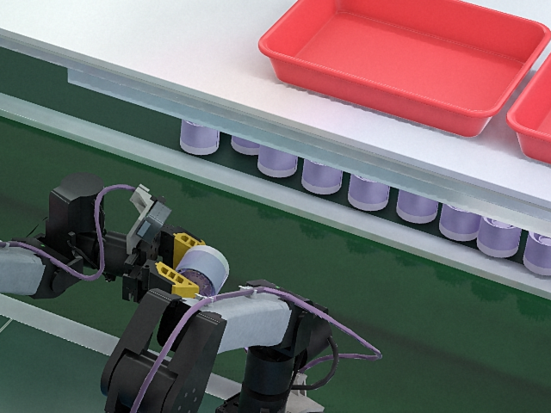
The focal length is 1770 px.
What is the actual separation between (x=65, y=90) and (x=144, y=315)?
1218mm

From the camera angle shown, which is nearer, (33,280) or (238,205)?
(33,280)

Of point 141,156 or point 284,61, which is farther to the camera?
point 141,156

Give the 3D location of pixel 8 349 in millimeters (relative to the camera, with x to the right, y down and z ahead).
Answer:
(-373, 200, 2467)

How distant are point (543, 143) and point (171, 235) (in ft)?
1.839

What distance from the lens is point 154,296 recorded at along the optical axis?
1.863 m

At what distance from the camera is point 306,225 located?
2.760 metres

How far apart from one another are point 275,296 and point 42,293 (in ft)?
1.328

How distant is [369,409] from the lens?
2.427 metres

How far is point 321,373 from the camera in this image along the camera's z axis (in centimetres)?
248.0

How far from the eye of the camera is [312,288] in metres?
2.634

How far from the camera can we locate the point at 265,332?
6.518 ft

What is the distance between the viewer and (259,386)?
208.3 centimetres

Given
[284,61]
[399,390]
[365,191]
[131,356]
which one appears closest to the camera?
[131,356]

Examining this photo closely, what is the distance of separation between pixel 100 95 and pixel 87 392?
75.0 centimetres

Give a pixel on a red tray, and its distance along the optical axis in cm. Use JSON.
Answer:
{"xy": [440, 53], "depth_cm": 223.1}

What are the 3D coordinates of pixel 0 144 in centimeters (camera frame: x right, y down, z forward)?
(-45.1, -10.2, 289.6)

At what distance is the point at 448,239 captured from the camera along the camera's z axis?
2.728m
